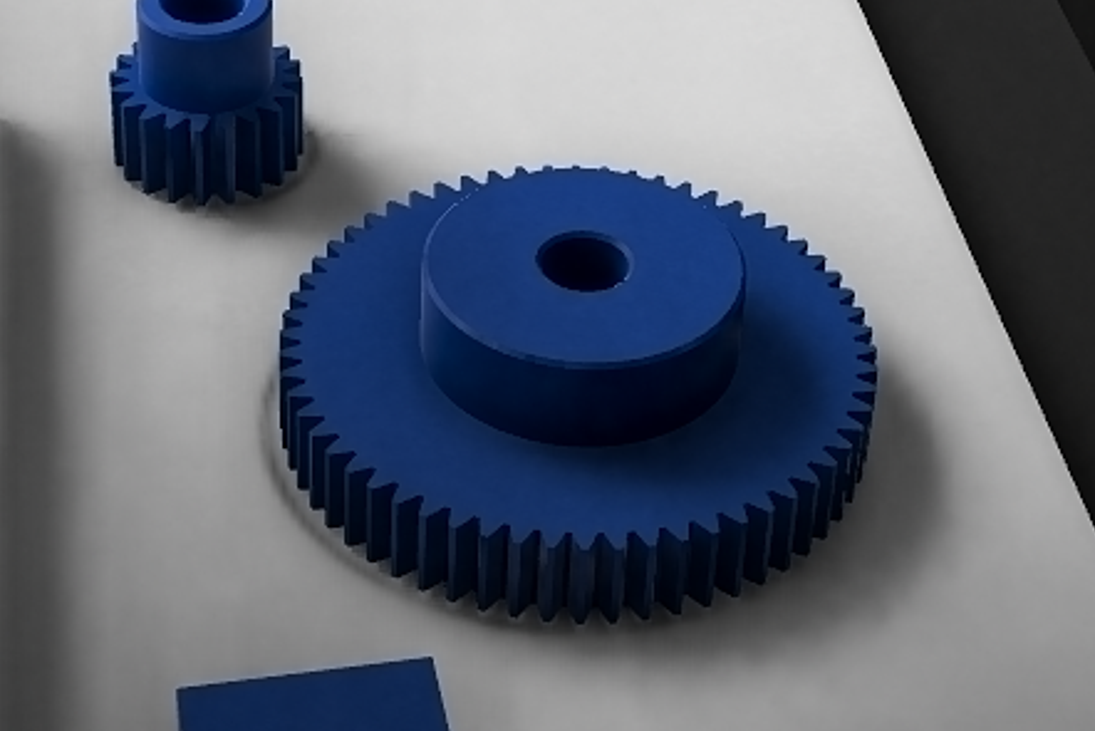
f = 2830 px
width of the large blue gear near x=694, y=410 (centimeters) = 6.0
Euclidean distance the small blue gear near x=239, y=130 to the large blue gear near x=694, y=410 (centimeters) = 7.0
